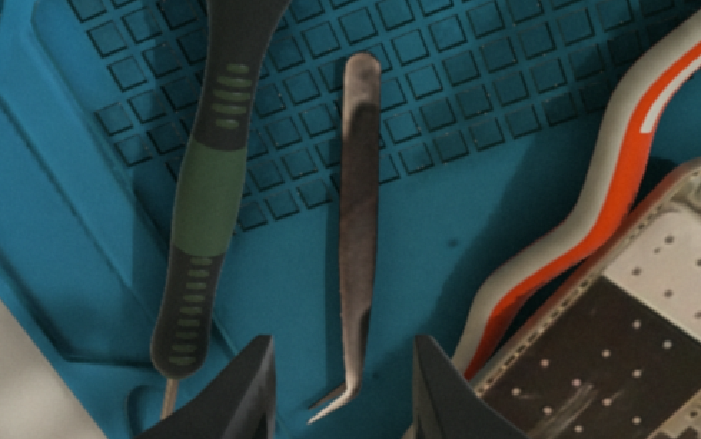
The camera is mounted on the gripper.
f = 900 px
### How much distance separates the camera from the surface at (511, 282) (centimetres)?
19.5cm

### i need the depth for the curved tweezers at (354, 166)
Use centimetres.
19.1cm

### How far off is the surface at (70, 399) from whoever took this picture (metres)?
0.235m

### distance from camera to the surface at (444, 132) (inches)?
7.4in

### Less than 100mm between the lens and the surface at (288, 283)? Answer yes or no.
No

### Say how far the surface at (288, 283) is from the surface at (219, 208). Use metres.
0.034m

